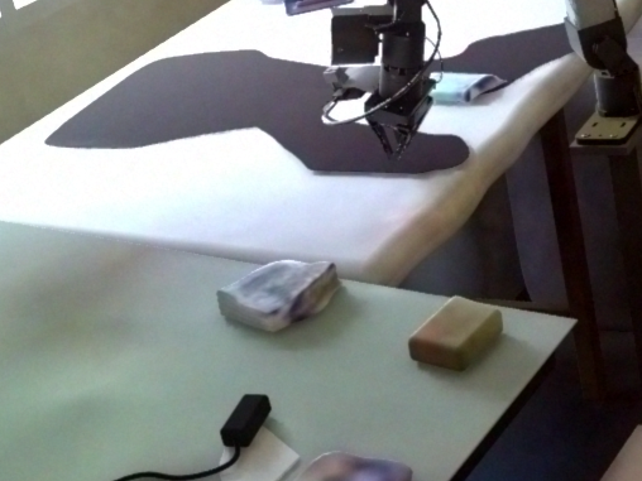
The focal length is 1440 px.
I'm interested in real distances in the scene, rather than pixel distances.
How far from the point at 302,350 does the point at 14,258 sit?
1.795 feet

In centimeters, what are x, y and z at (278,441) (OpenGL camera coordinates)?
(-4.2, -20.2, -146.8)

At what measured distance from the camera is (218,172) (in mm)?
2130

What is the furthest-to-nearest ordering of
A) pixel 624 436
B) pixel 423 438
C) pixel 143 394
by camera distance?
pixel 624 436
pixel 143 394
pixel 423 438

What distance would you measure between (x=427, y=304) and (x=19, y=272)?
0.595 metres

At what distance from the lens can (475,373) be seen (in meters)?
1.516

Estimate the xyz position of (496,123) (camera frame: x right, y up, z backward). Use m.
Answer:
(0.253, 0.170, -2.073)

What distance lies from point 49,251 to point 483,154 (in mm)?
607

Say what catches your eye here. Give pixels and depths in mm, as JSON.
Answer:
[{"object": "black charger", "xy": [234, 428], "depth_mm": 1463}, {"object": "tan block", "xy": [441, 345], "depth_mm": 1520}, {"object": "dark purple garment", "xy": [239, 89], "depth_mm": 2451}]

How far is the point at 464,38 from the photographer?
2454 millimetres

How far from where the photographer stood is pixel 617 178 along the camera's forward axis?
1978 mm

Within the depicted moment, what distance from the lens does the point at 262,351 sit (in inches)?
64.57

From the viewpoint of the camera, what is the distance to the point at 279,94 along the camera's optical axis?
2.382 metres

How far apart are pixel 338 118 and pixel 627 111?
500 millimetres

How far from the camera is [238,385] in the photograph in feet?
5.196

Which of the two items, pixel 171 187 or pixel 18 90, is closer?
pixel 171 187

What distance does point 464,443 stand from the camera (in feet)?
4.614

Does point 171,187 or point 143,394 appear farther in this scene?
point 171,187
